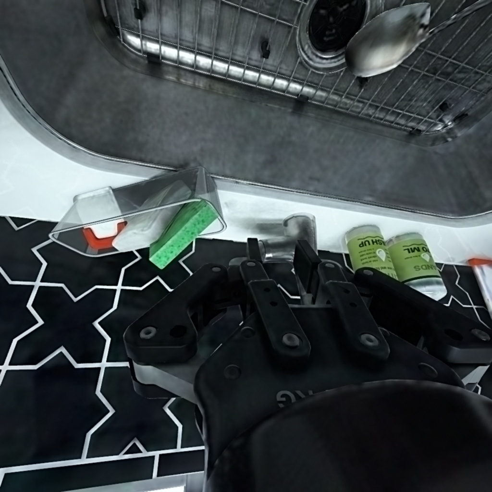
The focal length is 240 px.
I want to know the distance between the gripper fingertips and the clear sponge caddy at (179, 185). Round it.
16 cm.

For this frame, decide whether the end effector is aligned with the green sponge at (187, 218) to within 5 cm. (yes/no)
No.

Say the move that gets the fingers lined up with the metal utensil at (386, 38). Round it.
Right 20 cm; up 21 cm.

In this image, is the sink grid at (264, 46) less than 70 cm from the tips of the fingers? (yes/no)
Yes.

does the gripper need to shift right to line up with point (70, 126)
(yes/no)
No.

What movement along the gripper's own three axes takes its tips to point (146, 69)? Round it.
Left 17 cm; up 17 cm; forward 31 cm.

which way in the cam pic up or down so the jaws face point (177, 424)
Down.

Along the gripper's pointing direction, how far is the fingertip plane from the metal utensil at (386, 38)? Round it.
29 cm.

